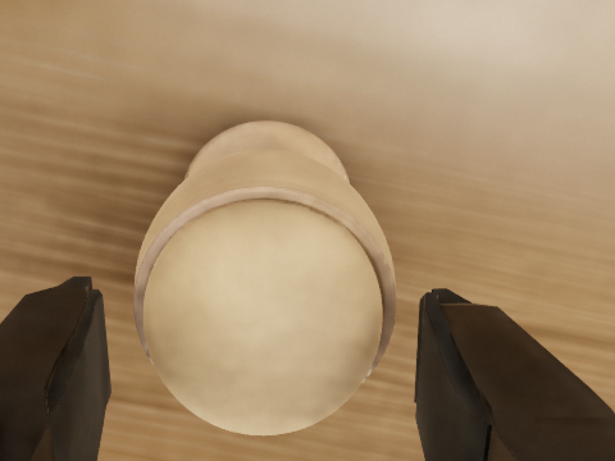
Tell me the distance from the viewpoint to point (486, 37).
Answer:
17.5 cm.
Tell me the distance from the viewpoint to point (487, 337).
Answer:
11.1 cm.
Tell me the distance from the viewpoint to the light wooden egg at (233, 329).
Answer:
11.4 cm.
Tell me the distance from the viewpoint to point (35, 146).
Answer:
18.0 cm.
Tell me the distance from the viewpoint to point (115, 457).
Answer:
21.4 cm.
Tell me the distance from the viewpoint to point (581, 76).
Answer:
17.9 cm.
